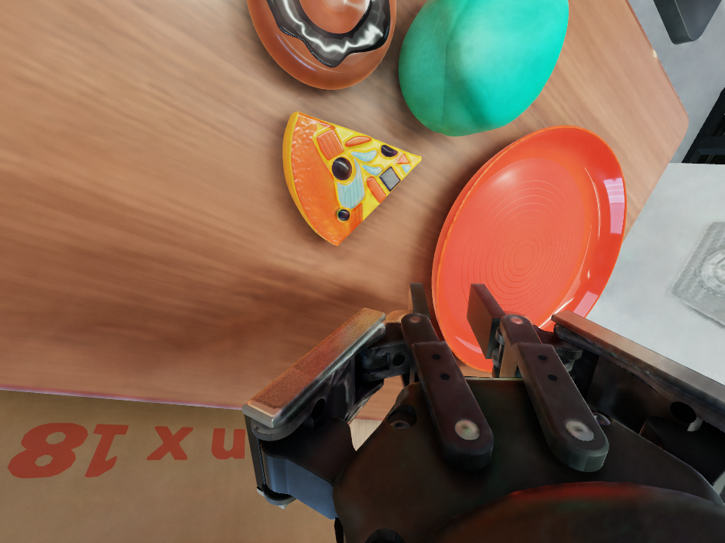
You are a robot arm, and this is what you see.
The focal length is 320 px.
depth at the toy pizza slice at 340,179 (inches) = 6.2
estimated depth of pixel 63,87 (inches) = 5.0
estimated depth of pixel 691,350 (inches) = 13.5
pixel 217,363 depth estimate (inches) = 7.2
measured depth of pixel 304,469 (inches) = 3.1
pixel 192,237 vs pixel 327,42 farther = pixel 192,237
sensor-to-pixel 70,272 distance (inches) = 5.8
